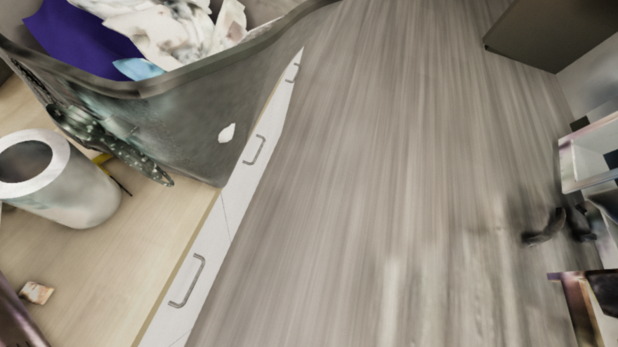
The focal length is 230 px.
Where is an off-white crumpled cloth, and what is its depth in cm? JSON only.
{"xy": [166, 32], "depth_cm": 31.7}
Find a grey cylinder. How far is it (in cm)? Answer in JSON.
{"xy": [36, 166], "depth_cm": 34.6}
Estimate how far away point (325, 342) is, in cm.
110.4
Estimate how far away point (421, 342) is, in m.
1.16
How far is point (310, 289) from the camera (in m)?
1.20
